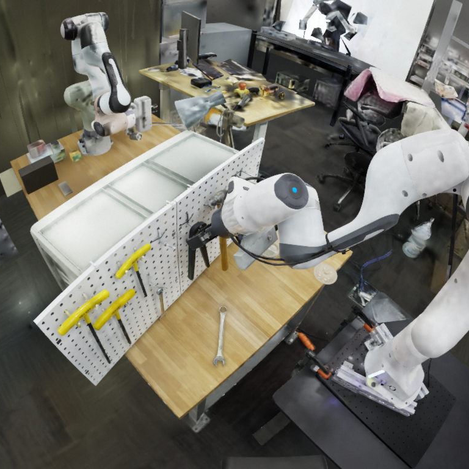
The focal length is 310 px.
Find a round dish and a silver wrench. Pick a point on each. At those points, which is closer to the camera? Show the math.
Round dish: pixel (328, 276), depth: about 110.9 cm
Silver wrench: pixel (217, 359), depth: about 86.4 cm
Comparison: 86.4 < 110.9
Closer: silver wrench
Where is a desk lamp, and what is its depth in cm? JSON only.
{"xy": [194, 107], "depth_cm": 91.6}
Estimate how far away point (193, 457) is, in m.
1.223
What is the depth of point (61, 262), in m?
0.578
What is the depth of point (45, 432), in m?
1.156
